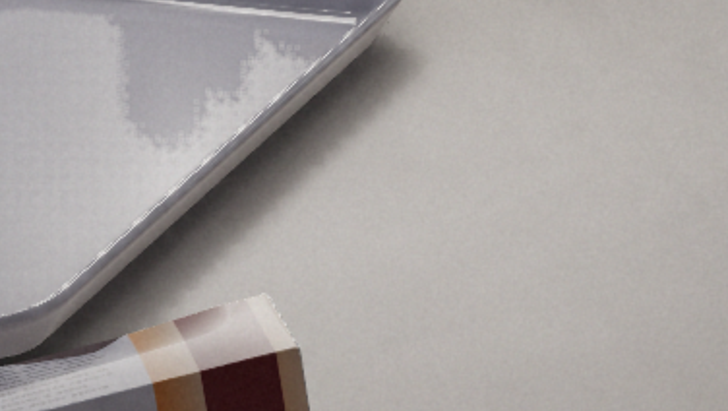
Q1. Of the surface at x=721, y=396 and the surface at x=506, y=132, which sits deeper in the scene?
A1. surface at x=506, y=132

Q2. Which is closer to where the photo was taken from, the surface at x=312, y=305 or the surface at x=210, y=377?
A2. surface at x=210, y=377

Q3. distance from camera to the surface at x=415, y=404? I need it in cm. Leave out the unit.
A3. 88.7

Q4. What distance separates the surface at x=550, y=51 from the camera? I need it in cm. Leave out the unit.
A4. 108.0

Q5. depth from camera for the surface at x=386, y=268
I need it in cm. Leave out the unit.
A5. 95.9

